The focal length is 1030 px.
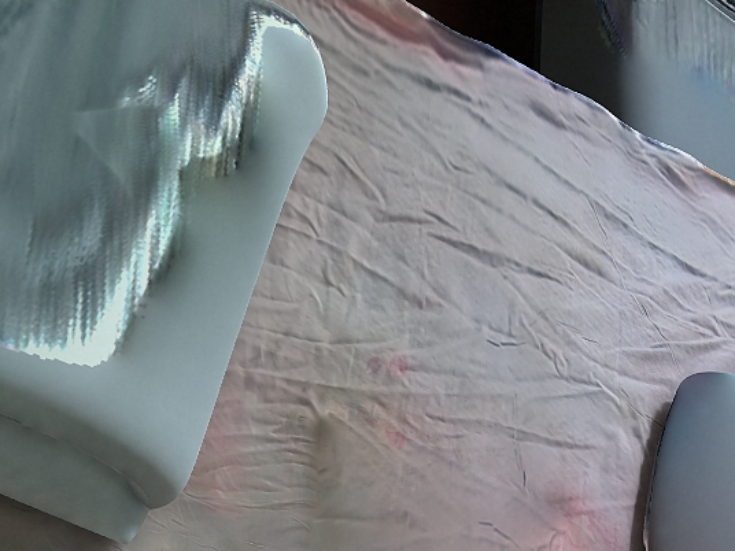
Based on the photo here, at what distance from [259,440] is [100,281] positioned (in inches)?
10.08

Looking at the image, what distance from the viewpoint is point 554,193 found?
1.24 metres

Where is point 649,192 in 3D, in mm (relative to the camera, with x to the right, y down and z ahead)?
(351, -103, 1334)

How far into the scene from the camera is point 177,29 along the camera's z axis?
0.83 meters

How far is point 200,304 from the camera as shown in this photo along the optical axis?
2.547 ft

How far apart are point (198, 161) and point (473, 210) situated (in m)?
0.43

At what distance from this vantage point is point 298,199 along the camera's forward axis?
1027 millimetres

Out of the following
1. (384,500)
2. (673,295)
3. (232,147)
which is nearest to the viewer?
(232,147)

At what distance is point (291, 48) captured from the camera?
0.91 metres

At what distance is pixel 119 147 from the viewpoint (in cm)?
76.5

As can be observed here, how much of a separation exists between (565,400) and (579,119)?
1.241 ft

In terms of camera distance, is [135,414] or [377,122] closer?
[135,414]

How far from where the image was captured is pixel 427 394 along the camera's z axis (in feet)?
3.39

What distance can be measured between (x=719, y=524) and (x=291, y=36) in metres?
0.67

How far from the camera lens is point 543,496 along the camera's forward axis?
106.7 centimetres

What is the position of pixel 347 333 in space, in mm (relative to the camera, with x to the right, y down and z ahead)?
(-20, 57, 1005)

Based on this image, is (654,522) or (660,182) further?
(660,182)

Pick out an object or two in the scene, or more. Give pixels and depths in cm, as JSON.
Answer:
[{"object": "pale folded quilt", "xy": [66, 204], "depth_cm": 73.0}]
